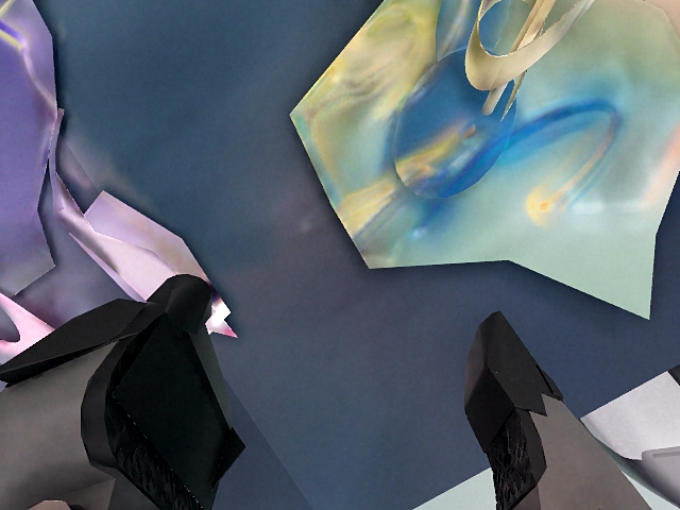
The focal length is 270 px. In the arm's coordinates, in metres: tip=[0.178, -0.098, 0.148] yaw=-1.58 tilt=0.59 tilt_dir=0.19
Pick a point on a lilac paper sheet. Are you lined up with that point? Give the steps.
Lilac paper sheet: at (111, 222)
Spot straight below the gripper: (358, 297)
Gap right in the image ~ -0.142 m
Gap up in the image ~ 0.042 m
Image right, in the arm's axes = (cos(yaw), sin(yaw)) = (cos(-1.58), sin(-1.58)) = (-0.009, -1.000)
Image up, in the arm's axes = (-sin(yaw), cos(yaw)) = (1.000, -0.009)
Move = gap right * image right + gap up * image up = -0.142 * (-0.009, -1.000) + 0.042 * (1.000, -0.009) = (0.043, 0.142) m
Goal = tip + move = (0.178, -0.098) + (0.043, 0.142) = (0.221, 0.044) m
Length of the move = sqrt(0.043**2 + 0.142**2) = 0.148 m
Lined up (within 0.02 m)? 0.148 >= 0.02, so no
